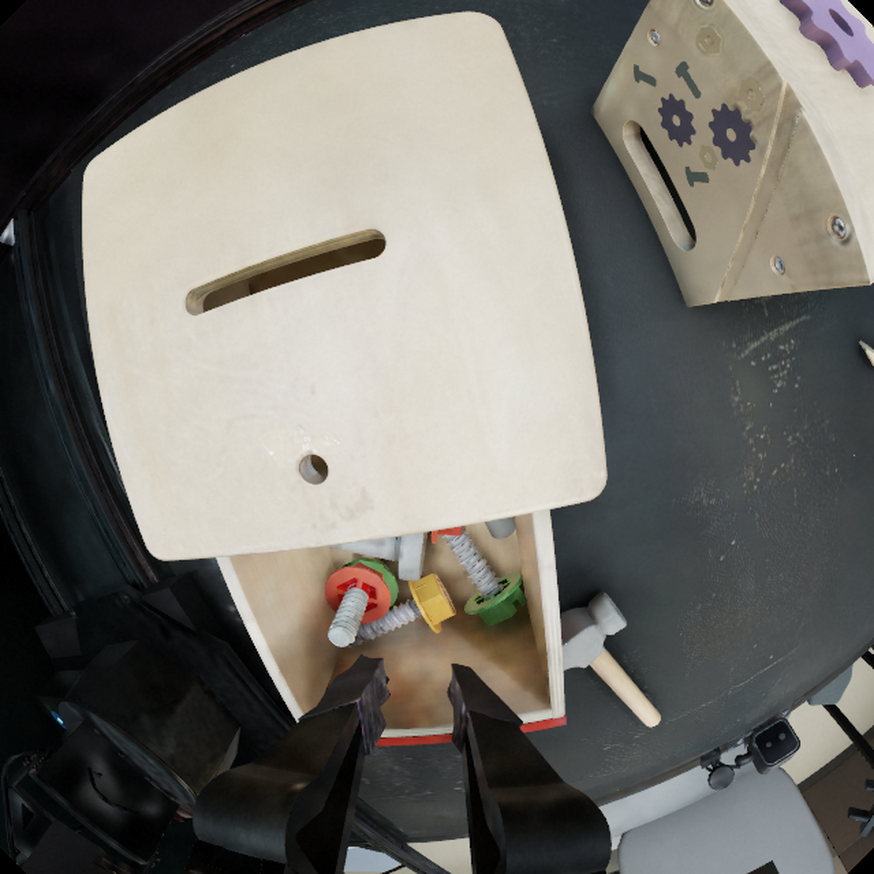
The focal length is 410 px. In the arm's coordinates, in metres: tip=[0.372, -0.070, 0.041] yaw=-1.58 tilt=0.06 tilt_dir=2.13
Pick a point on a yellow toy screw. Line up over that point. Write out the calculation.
Yellow toy screw: pixel (443, 608)
Going straight down, the gripper lands at: (433, 548)
Gap right in the image ≈ 0.006 m
Gap up in the image ≈ -0.020 m
Image right, in the arm's axes = (cos(yaw), sin(yaw)) = (cos(-1.58), sin(-1.58)) = (-0.009, -1.000)
Image up, in the arm's axes = (-sin(yaw), cos(yaw)) = (1.000, -0.009)
Move = gap right × image right + gap up × image up = 0.006 × (-0.009, -1.000) + (-0.020) × (1.000, -0.009) = (-0.020, -0.006) m
Goal = tip + move = (0.372, -0.070) + (-0.020, -0.006) = (0.352, -0.076) m
Length of the move = √((-0.020)² + (-0.006)²) = 0.021 m
Lined up already (within 0.02 m)? 0.021 ≥ 0.02, so no
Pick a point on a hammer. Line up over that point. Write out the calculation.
Hammer: pixel (593, 624)
Going straight down, the gripper lands at: (433, 548)
Gap right in the image ≈ 0.092 m
Gap up in the image ≈ -0.046 m
Image right, in the arm's axes = (cos(yaw), sin(yaw)) = (cos(-1.58), sin(-1.58)) = (-0.009, -1.000)
Image up, in the arm's axes = (-sin(yaw), cos(yaw)) = (1.000, -0.009)
Move = gap right × image right + gap up × image up = 0.092 × (-0.009, -1.000) + (-0.046) × (1.000, -0.009) = (-0.047, -0.092) m
Goal = tip + move = (0.372, -0.070) + (-0.047, -0.092) = (0.325, -0.162) m
Length of the move = √((-0.047)² + (-0.092)²) = 0.103 m
Lined up already (within 0.02 m)? 0.103 ≥ 0.02, so no
